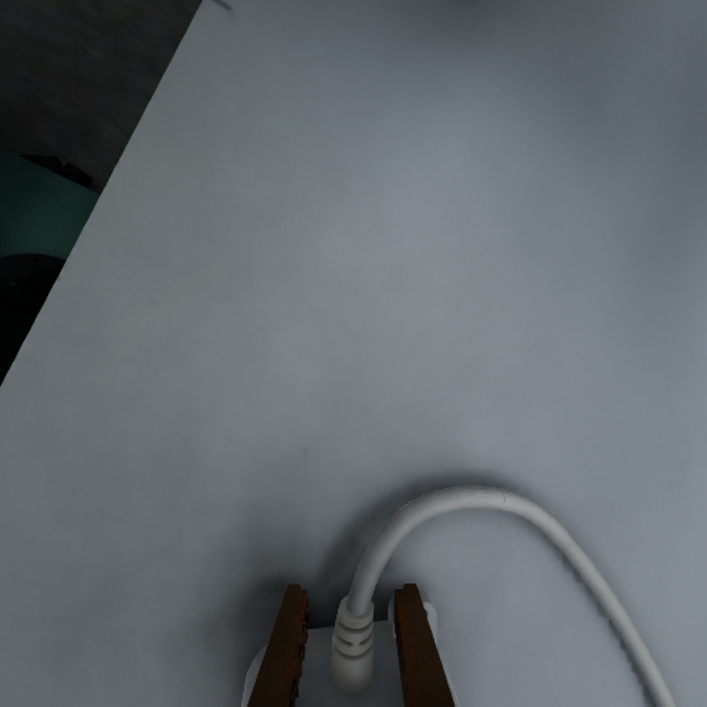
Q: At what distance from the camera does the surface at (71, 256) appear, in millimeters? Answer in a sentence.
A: The surface at (71, 256) sits 96 millimeters from the camera.
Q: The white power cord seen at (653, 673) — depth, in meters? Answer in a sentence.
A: The camera is separated from the white power cord seen at (653, 673) by 0.119 meters.
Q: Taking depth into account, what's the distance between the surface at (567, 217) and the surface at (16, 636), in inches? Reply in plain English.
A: Straight-line distance, the surface at (567, 217) to the surface at (16, 636): 9.5 inches.
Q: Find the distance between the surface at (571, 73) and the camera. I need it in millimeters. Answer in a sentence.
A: The surface at (571, 73) is at a depth of 121 millimeters.
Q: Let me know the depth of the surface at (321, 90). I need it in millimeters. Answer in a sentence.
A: The surface at (321, 90) appears at a camera distance of 107 millimeters.
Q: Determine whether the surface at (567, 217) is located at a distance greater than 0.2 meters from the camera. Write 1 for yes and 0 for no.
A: 0
